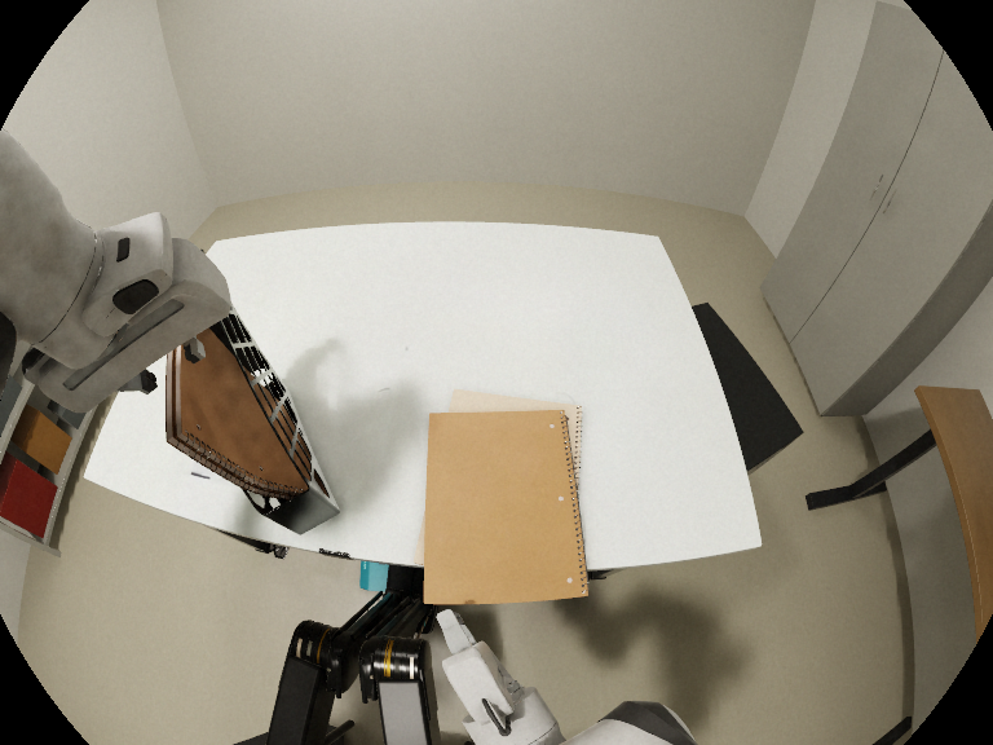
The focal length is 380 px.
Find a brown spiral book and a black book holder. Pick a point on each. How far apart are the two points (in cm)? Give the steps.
Brown spiral book: pixel (513, 527), depth ≈ 44.7 cm
Black book holder: pixel (300, 508), depth ≈ 39.4 cm
Offset across the image ≈ 25.8 cm
Depth offset = 44.7 - 39.4 = 5.3 cm
Straight-line distance = √(offset across the image² + depth offset²) = √(25.8² + 5.3²) = 26.3 cm
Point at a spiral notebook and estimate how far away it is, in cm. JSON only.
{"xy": [482, 405], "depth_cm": 56.3}
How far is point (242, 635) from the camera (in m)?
0.858
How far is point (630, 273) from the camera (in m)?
0.779
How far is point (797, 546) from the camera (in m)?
1.060
